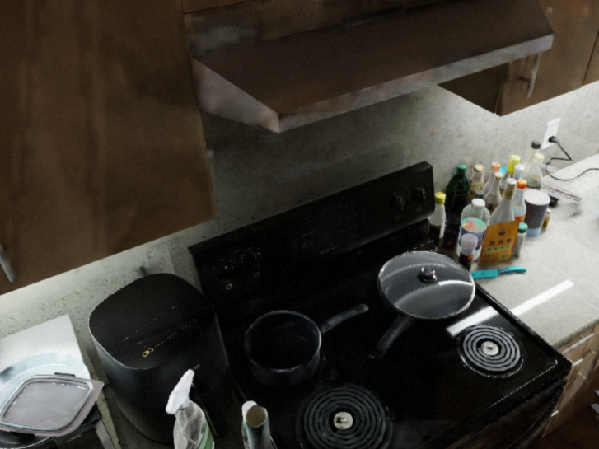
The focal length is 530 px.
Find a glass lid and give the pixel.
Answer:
(416, 293)

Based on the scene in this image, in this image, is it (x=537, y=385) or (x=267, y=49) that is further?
(x=537, y=385)

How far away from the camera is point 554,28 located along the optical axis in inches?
47.62

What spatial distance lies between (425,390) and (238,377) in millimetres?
470

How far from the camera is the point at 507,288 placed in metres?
1.620

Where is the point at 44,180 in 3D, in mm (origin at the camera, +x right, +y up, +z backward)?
(-382, 66, -806)

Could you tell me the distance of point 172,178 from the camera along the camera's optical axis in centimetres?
91.3

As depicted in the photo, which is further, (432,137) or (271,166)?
(432,137)

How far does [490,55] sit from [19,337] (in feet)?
3.753

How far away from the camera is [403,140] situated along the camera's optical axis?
1575mm

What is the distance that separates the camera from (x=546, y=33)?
0.993 meters

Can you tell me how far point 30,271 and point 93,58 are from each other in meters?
0.365

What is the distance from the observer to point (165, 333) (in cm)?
116.8

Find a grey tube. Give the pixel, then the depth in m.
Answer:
(257, 420), 1.058 m

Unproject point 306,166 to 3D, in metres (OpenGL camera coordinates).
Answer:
(0.019, 0.157, -1.437)

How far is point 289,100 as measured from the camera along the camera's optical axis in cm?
79.8

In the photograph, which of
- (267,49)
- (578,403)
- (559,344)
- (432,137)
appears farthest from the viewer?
(578,403)

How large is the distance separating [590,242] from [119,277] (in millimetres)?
1512

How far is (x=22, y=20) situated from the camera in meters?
0.683

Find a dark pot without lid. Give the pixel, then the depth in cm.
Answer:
[271,358], 137.5 cm
